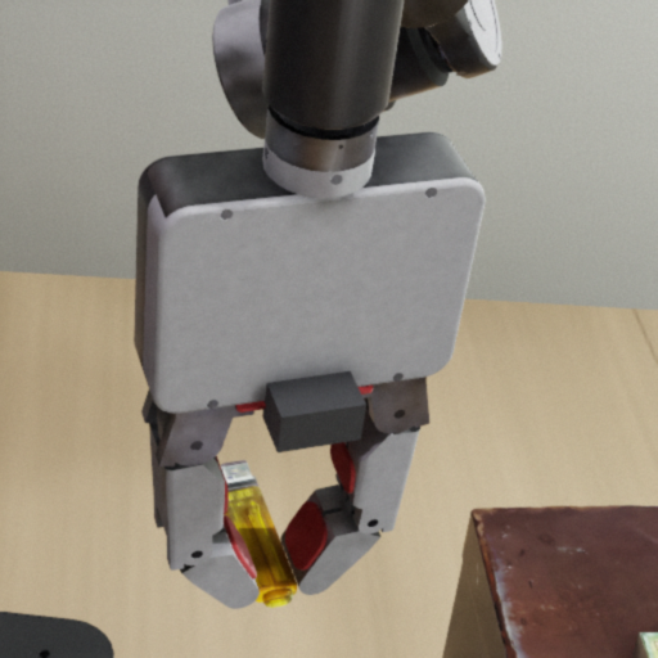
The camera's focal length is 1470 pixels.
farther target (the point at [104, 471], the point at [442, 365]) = point at [104, 471]
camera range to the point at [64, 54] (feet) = 8
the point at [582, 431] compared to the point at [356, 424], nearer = point at [356, 424]
